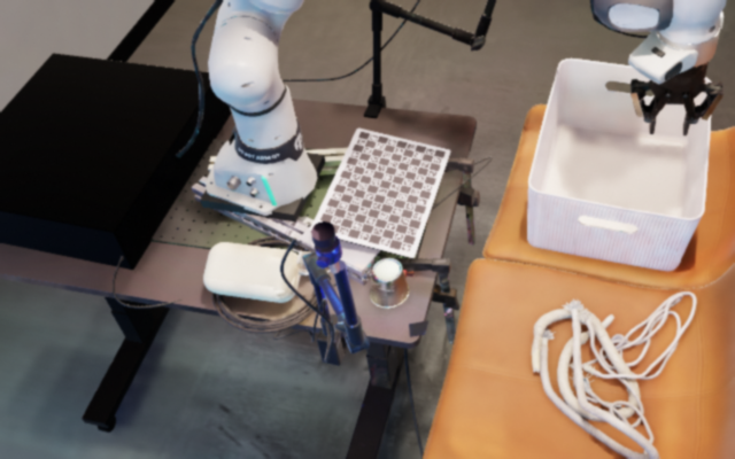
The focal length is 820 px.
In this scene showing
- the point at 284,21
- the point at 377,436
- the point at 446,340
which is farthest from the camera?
the point at 446,340

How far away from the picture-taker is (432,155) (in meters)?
1.660

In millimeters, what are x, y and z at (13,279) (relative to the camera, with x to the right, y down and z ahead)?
(-706, 100, 1636)

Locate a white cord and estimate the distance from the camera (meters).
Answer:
(640,411), 1.314 meters

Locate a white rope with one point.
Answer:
(650, 321)

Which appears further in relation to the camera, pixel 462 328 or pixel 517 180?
pixel 517 180

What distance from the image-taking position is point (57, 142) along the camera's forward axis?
170.5 cm

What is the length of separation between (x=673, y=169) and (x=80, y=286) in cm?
118.9

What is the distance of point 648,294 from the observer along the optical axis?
1441mm

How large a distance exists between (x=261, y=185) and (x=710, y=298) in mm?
818

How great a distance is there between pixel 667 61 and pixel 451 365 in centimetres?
60.8

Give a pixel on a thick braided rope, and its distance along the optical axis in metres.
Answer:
[578,327], 1.390 metres

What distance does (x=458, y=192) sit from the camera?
1.662m

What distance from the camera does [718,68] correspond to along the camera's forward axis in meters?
2.909

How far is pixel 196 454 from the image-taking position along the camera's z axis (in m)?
2.146

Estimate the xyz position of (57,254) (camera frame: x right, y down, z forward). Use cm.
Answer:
(-62.2, 5.0, 164.9)

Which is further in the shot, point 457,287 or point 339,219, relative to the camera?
point 457,287

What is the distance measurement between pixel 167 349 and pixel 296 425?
48.1 centimetres

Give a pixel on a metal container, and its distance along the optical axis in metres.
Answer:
(389,285), 1.443 metres

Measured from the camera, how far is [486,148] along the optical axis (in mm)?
2780

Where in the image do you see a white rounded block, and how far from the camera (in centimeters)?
(226, 270), 146.2 centimeters

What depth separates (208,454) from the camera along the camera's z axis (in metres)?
2.142
